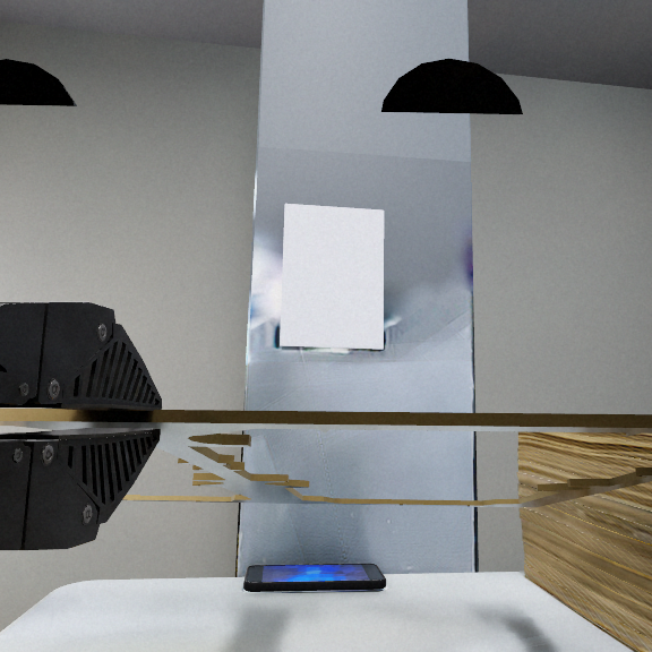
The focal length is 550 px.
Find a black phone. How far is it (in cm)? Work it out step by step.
Pixel: (297, 576)
Opposite edges: (244, 578), (383, 576)
Size in the image = sqrt((383 - 244)**2 + (578 - 576)**2) = 139 px
Physical size ~ 16.9 cm
Depth = focal length * physical size / size in the image = 550 * 16.9 / 139 = 66.9 cm
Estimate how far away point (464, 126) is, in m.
0.865
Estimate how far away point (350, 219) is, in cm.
81.6
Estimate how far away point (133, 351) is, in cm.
17.8
